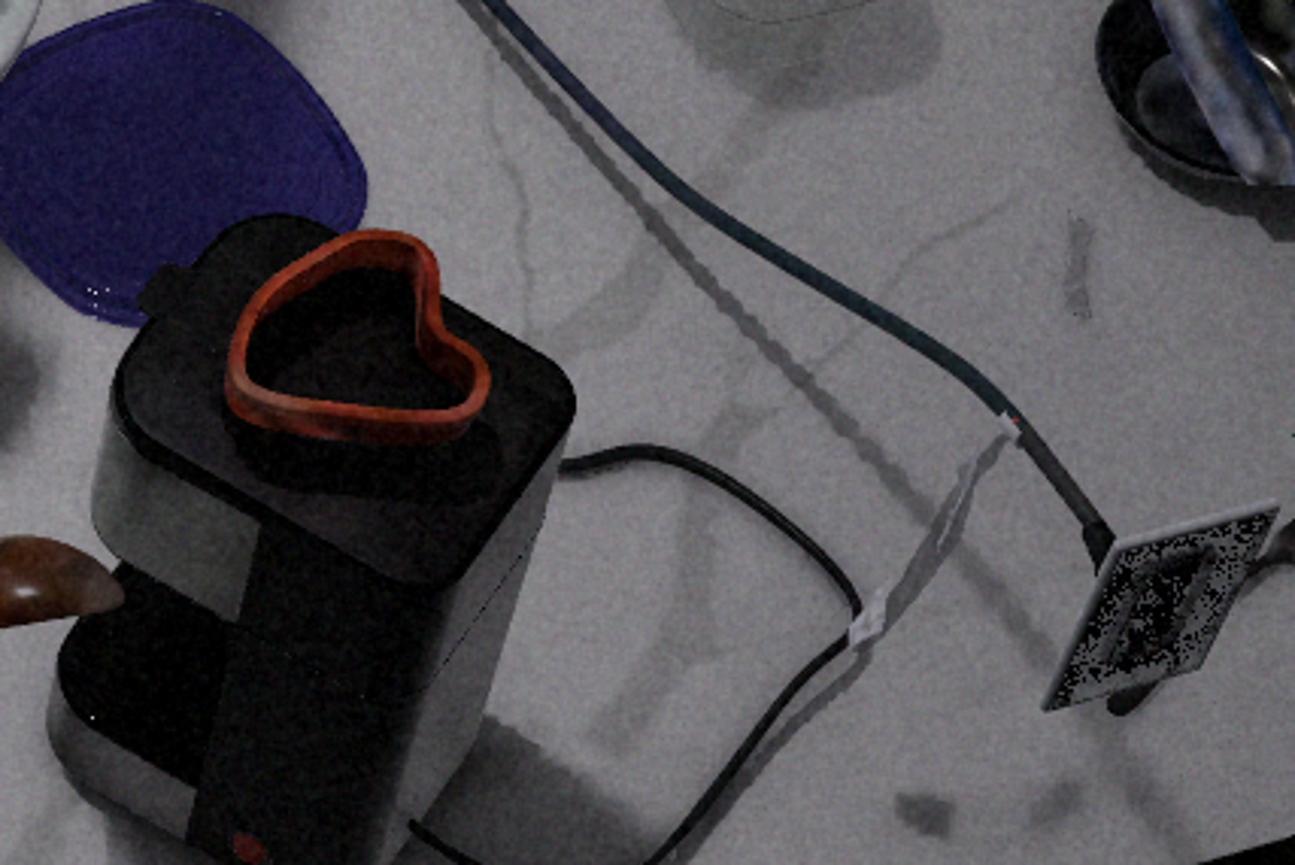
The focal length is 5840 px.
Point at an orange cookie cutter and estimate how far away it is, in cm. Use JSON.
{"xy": [456, 371], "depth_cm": 234.8}
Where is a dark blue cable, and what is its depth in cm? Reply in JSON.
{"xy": [783, 259], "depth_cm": 263.4}
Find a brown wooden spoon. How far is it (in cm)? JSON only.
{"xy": [7, 572], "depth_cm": 231.1}
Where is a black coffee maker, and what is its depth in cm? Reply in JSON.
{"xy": [341, 702], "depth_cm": 238.7}
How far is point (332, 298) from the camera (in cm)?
238.7
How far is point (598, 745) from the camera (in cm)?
258.6
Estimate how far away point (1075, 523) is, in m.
2.700
